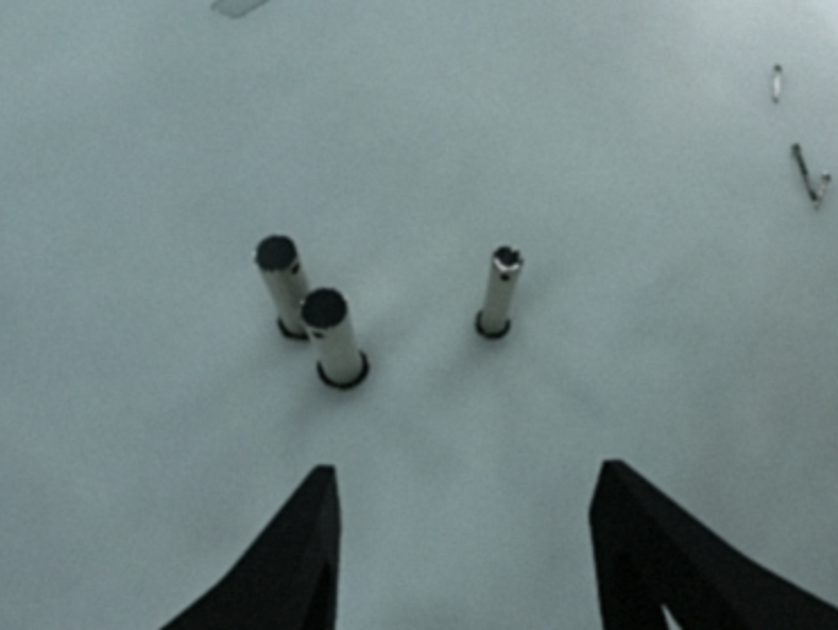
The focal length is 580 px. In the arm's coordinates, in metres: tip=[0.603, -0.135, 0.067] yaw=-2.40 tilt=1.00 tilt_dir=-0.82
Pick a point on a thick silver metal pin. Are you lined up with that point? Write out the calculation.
Thick silver metal pin: at (327, 325)
Going straight down, the gripper lands at: (439, 547)
Gap right in the picture: about -0.044 m
Gap up in the picture: about 0.078 m
Picture right, in the arm's axes = (cos(yaw), sin(yaw)) = (cos(-2.40), sin(-2.40)) = (-0.737, -0.675)
Picture up, in the arm's axes = (-sin(yaw), cos(yaw)) = (0.675, -0.737)
Move = gap right * picture right + gap up * picture up = -0.044 * (-0.737, -0.675) + 0.078 * (0.675, -0.737) = (0.085, -0.028) m
Goal = tip + move = (0.603, -0.135) + (0.085, -0.028) = (0.688, -0.163) m
Length of the move = sqrt(0.085^2 + (-0.028)^2) = 0.089 m
Lined up (within 0.02 m)? 0.089 >= 0.02, so no
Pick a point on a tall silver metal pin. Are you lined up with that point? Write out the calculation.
Tall silver metal pin: at (277, 270)
Going straight down, the gripper lands at: (439, 547)
Gap right in the picture: about -0.065 m
Gap up in the picture: about 0.102 m
Picture right, in the arm's axes = (cos(yaw), sin(yaw)) = (cos(-2.40), sin(-2.40)) = (-0.737, -0.675)
Picture up, in the arm's axes = (-sin(yaw), cos(yaw)) = (0.675, -0.737)
Move = gap right * picture right + gap up * picture up = -0.065 * (-0.737, -0.675) + 0.102 * (0.675, -0.737) = (0.117, -0.031) m
Goal = tip + move = (0.603, -0.135) + (0.117, -0.031) = (0.720, -0.166) m
Length of the move = sqrt(0.117^2 + (-0.031)^2) = 0.121 m
Lined up (within 0.02 m)? 0.121 >= 0.02, so no
